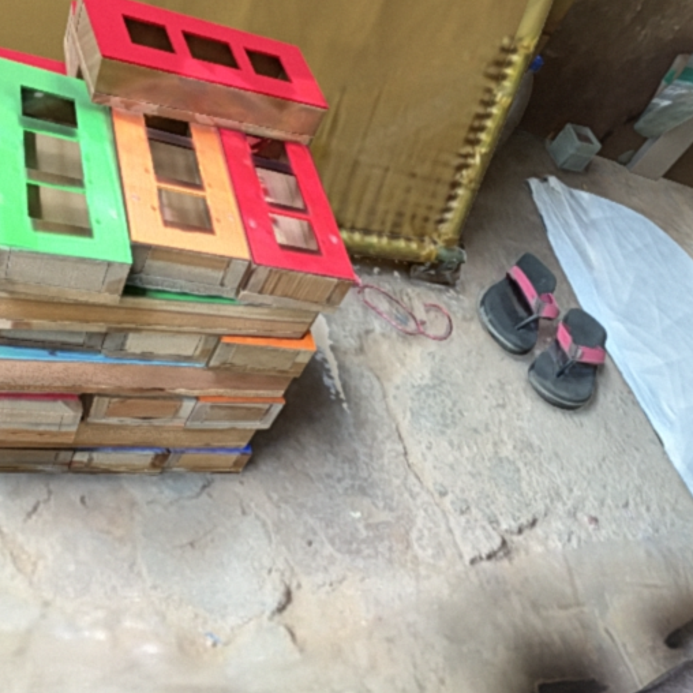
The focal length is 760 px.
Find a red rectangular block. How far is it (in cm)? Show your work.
Pixel: (135, 68)
Endpoints: (72, 40), (327, 111)
Size in the image = √((327 - 72)² + (111 - 40)²) = 265 px
Physical size ≈ 19.4 cm
Distance from the camera = focal length × physical size / size in the image = 760 × 19.4 / 265 = 55.6 cm
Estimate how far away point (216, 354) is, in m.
0.589
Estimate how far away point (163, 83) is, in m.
0.547
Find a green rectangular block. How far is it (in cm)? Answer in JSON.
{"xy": [32, 176], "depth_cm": 47.3}
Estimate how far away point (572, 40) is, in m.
1.444
